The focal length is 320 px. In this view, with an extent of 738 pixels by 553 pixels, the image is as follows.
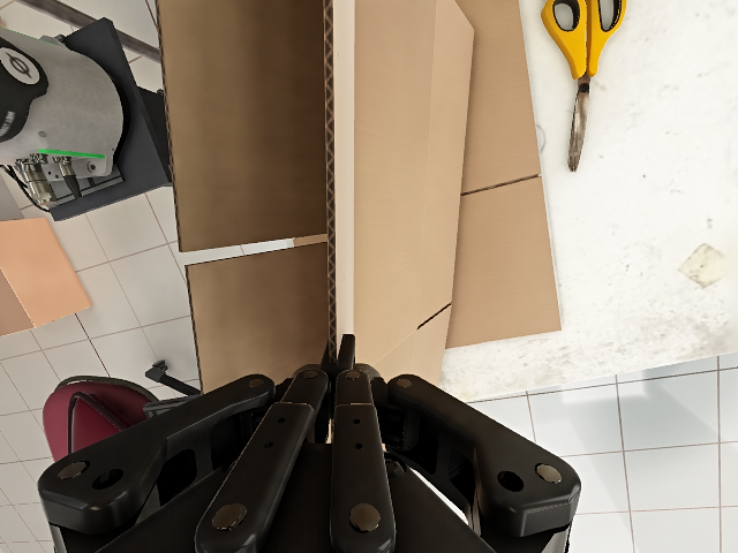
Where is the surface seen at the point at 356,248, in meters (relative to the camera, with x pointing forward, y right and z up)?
(0.233, -0.009, 0.021)

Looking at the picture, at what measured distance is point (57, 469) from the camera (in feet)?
0.24

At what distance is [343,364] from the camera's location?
0.13m

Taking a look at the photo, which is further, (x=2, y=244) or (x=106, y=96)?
(x=2, y=244)

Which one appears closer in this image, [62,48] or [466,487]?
[466,487]

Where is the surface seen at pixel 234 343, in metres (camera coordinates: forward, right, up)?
(0.173, -0.074, -0.037)

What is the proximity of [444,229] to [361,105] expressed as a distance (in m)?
0.21

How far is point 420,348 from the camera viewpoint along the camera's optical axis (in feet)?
1.26

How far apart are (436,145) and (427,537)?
332 mm

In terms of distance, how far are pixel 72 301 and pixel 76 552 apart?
1853 millimetres

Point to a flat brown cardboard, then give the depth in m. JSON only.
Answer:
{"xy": [501, 271], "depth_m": 0.439}

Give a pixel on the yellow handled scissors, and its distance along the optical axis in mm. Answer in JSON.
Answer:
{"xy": [581, 50], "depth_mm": 359}

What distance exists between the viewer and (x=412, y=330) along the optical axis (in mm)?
348

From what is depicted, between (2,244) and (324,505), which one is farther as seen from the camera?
(2,244)

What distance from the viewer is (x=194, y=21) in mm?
127

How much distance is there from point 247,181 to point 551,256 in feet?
1.33

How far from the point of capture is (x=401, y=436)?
107mm

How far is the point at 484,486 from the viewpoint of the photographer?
0.07 metres

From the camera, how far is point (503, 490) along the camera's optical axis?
6.9 centimetres
